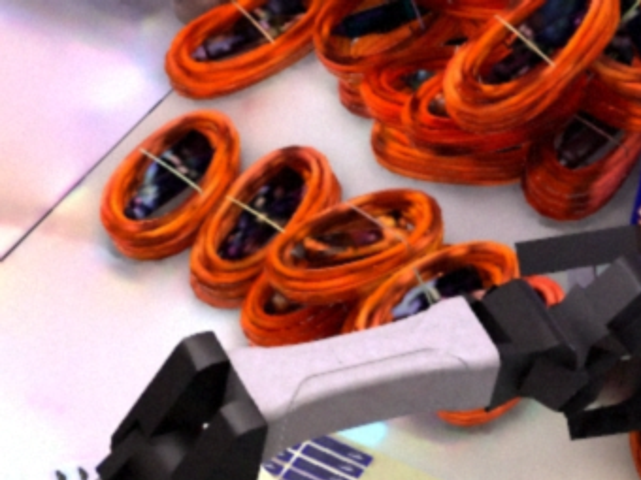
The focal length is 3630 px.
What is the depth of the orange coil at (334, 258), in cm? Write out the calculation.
True size ≈ 14.5 cm
Endpoints: (273, 289), (439, 206)
Size in the image = √((439 − 273)² + (289 − 206)²) = 186 px
Depth = focal length × true size / size in the image = 3630 × 14.5 / 186 = 283.0 cm
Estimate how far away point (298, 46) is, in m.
2.972
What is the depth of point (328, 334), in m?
2.804
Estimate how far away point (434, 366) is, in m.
2.427
